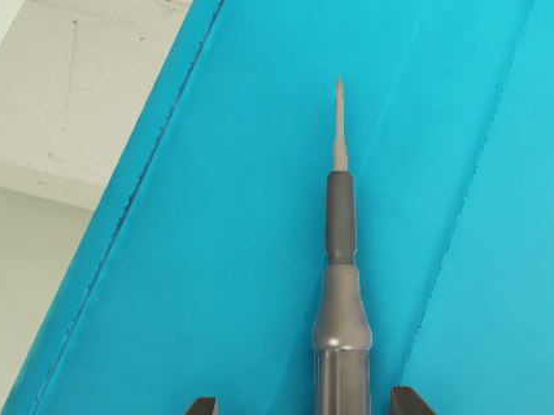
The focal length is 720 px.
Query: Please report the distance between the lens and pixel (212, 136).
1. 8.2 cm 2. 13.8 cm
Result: 2
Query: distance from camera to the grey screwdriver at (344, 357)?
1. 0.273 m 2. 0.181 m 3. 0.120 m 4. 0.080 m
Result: 3
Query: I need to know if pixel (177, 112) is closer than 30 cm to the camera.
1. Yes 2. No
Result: 1
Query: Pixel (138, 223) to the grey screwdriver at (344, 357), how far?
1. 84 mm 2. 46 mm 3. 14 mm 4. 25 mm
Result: 2
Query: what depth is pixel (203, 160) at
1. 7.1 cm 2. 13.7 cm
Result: 2
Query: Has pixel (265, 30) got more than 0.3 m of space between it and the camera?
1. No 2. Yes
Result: 1
